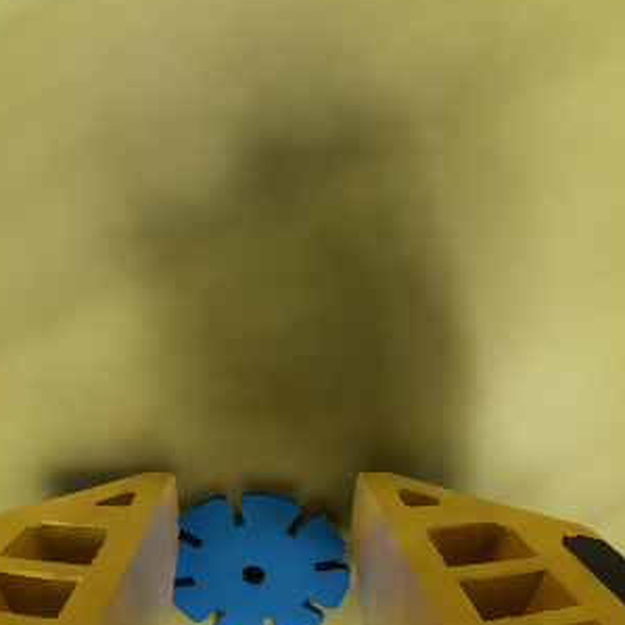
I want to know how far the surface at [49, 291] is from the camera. The scene depth at the surface at [49, 291] is 8.3 cm.
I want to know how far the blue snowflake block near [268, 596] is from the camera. The scene depth at the blue snowflake block near [268, 596] is 9.6 cm.
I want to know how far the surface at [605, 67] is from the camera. The scene depth at the surface at [605, 67] is 8.0 cm.
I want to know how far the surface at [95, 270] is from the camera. The scene depth at the surface at [95, 270] is 8.3 cm.
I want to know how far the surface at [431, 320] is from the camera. The scene depth at the surface at [431, 320] is 8.9 cm.
